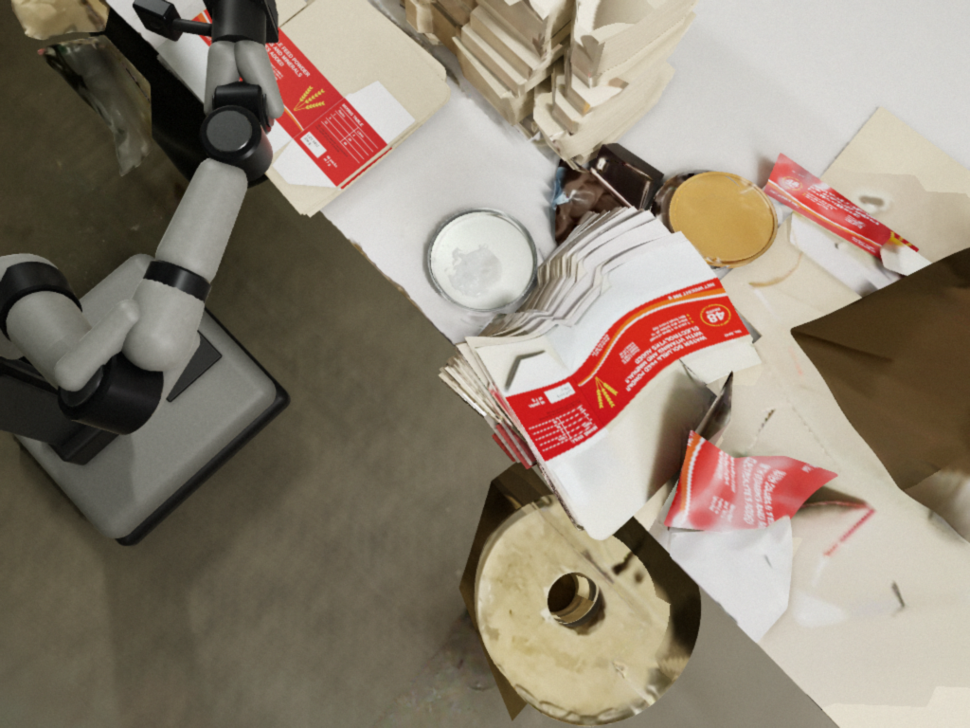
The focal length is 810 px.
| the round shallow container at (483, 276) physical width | 147mm |
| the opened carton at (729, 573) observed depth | 994mm |
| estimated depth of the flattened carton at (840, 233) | 1091mm |
